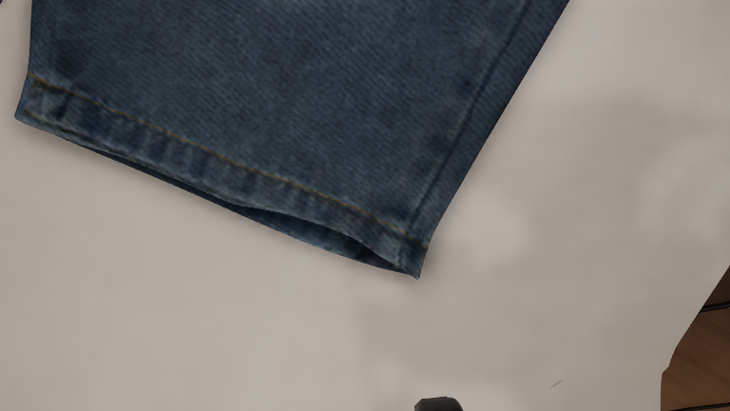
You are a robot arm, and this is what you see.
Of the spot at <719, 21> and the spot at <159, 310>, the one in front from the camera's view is the spot at <719, 21>.
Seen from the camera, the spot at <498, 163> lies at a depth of thirty-one centimetres.
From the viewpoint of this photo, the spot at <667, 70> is twenty-nine centimetres away.
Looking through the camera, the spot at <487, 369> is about thirty-two centimetres away.
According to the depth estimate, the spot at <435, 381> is thirty-two centimetres from the camera.
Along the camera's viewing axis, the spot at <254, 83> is thirty-one centimetres out.
